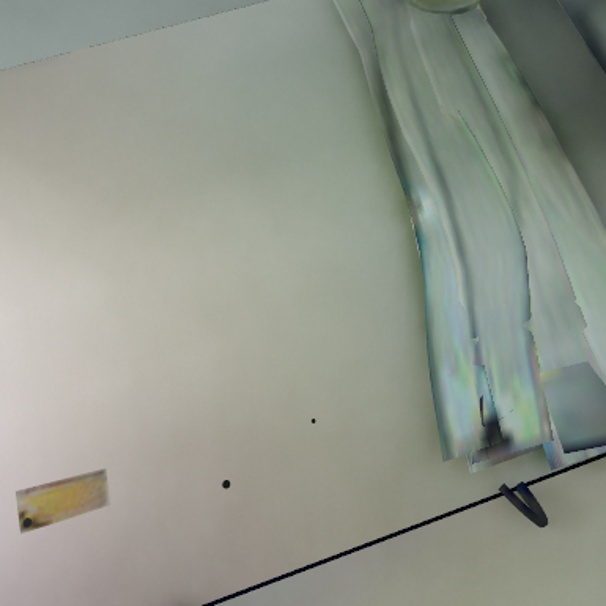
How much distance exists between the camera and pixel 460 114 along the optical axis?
14.6 cm

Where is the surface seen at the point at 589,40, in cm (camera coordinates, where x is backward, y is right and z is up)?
(-16.5, 10.0, 9.2)

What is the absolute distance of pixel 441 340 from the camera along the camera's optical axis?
14.0 cm

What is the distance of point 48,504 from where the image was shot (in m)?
0.14

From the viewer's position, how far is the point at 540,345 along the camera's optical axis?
139 millimetres

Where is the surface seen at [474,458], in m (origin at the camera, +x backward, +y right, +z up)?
(-0.134, 0.045, -0.040)

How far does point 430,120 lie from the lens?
148mm

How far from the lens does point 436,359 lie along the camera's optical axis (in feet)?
0.46

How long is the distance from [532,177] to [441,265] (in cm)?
3.8

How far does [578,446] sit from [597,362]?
0.87 inches

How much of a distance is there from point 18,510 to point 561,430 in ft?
0.47

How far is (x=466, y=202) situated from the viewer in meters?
0.14

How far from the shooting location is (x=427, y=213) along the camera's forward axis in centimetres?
14.2

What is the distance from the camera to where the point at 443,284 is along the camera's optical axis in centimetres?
13.8

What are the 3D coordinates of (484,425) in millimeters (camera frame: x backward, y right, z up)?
(-135, 48, -32)

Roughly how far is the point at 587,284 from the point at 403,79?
0.08m

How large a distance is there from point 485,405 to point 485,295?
0.097 ft

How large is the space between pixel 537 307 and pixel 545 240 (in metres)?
0.02
